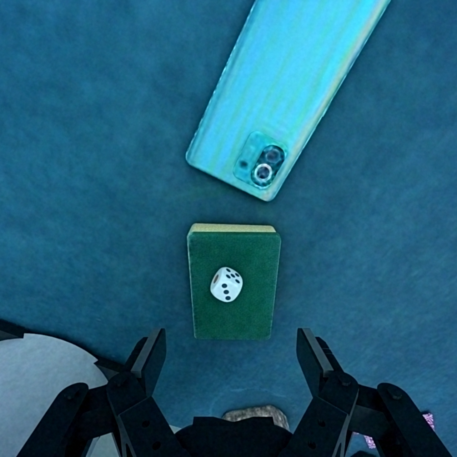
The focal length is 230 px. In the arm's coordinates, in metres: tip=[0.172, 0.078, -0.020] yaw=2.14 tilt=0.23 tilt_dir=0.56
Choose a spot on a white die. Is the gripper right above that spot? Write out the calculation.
White die: at (227, 284)
Going straight down, the gripper lands at: (230, 301)
Error right in the picture ≈ -0.002 m
Error up in the picture ≈ 0.030 m
Picture right, in the arm's axes = (cos(yaw), sin(yaw)) = (cos(2.14), sin(2.14)) = (-0.539, 0.842)
Picture up, in the arm's axes = (-sin(yaw), cos(yaw)) = (-0.842, -0.539)
Move = error right * picture right + error up * picture up = -0.002 * (-0.539, 0.842) + 0.030 * (-0.842, -0.539) = (-0.024, -0.018) m
Goal = tip + move = (0.172, 0.078) + (-0.024, -0.018) = (0.148, 0.060) m
Distance to move = sqrt((-0.024)^2 + (-0.018)^2) = 0.030 m
Lined up (within 0.02 m)? 0.030 >= 0.02, so no
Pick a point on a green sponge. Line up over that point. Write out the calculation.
Green sponge: at (255, 248)
Going straight down, the gripper lands at: (230, 301)
Error right in the picture ≈ 0.018 m
Error up in the picture ≈ 0.048 m
Picture right, in the arm's axes = (cos(yaw), sin(yaw)) = (cos(2.14), sin(2.14)) = (-0.539, 0.842)
Picture up, in the arm's axes = (-sin(yaw), cos(yaw)) = (-0.842, -0.539)
Move = error right * picture right + error up * picture up = 0.018 * (-0.539, 0.842) + 0.048 * (-0.842, -0.539) = (-0.050, -0.011) m
Goal = tip + move = (0.172, 0.078) + (-0.050, -0.011) = (0.122, 0.067) m
Distance to move = sqrt((-0.050)^2 + (-0.011)^2) = 0.051 m
Lined up before the move (within 0.02 m)? 0.051 >= 0.02, so no
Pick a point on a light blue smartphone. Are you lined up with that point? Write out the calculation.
Light blue smartphone: at (296, 71)
Going straight down, the gripper lands at: (230, 301)
Error right in the picture ≈ 0.040 m
Error up in the picture ≈ 0.159 m
Picture right, in the arm's axes = (cos(yaw), sin(yaw)) = (cos(2.14), sin(2.14)) = (-0.539, 0.842)
Picture up, in the arm's axes = (-sin(yaw), cos(yaw)) = (-0.842, -0.539)
Move = error right * picture right + error up * picture up = 0.040 * (-0.539, 0.842) + 0.159 * (-0.842, -0.539) = (-0.155, -0.052) m
Goal = tip + move = (0.172, 0.078) + (-0.155, -0.052) = (0.017, 0.026) m
Distance to move = sqrt((-0.155)^2 + (-0.052)^2) = 0.163 m
Lined up (within 0.02 m)? 0.163 >= 0.02, so no
